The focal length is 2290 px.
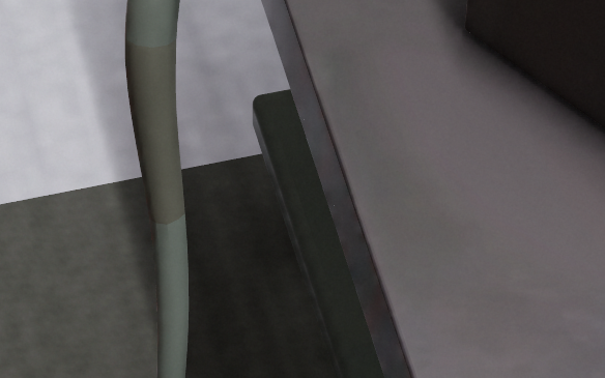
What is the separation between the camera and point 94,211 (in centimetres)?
151.2

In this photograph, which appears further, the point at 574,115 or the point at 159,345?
the point at 159,345

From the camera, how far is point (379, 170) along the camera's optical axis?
0.447 metres

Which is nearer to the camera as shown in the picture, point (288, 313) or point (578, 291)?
point (578, 291)

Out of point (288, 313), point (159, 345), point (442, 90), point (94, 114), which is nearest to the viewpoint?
point (442, 90)

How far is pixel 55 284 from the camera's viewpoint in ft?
4.838

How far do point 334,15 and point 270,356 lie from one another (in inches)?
38.59

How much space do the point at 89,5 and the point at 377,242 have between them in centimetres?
121.3

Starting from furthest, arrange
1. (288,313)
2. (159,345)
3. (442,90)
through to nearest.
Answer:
1. (288,313)
2. (159,345)
3. (442,90)

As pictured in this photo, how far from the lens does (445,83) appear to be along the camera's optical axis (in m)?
0.461

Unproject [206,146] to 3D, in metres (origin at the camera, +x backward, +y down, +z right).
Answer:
(-1.549, -0.029, -0.065)

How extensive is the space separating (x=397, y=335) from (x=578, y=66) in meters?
0.067

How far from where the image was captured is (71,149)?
5.071ft

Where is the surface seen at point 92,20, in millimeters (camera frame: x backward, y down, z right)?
(-1620, -119, -148)

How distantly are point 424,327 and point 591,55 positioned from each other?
6.4cm

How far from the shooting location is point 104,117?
5.131 ft

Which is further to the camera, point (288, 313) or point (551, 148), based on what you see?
point (288, 313)

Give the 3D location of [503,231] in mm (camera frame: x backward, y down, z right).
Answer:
(-438, 8, 38)

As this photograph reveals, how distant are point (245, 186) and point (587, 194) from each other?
1.088 m

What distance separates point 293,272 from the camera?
148.3 cm

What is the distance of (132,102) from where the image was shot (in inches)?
20.62

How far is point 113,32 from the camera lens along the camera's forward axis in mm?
1613
